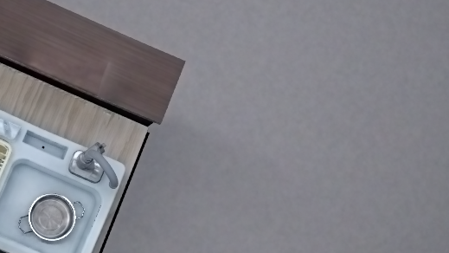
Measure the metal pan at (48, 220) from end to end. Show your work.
Physical size: about 10.2 cm
Edge pixels: (36, 235), (67, 198)
Apparent size = sqrt((67 - 36)^2 + (235 - 198)^2) = 48 px
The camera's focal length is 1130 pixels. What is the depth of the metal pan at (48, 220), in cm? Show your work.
Distance from the camera = focal length * physical size / apparent size = 1130 * 10.2 / 48 = 240.1 cm
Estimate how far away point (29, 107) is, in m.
2.486
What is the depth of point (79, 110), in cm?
250.7
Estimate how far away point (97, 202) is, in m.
2.427
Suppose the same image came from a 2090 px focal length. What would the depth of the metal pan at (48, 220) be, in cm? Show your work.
Distance from the camera = focal length * physical size / apparent size = 2090 * 10.2 / 48 = 444.1 cm
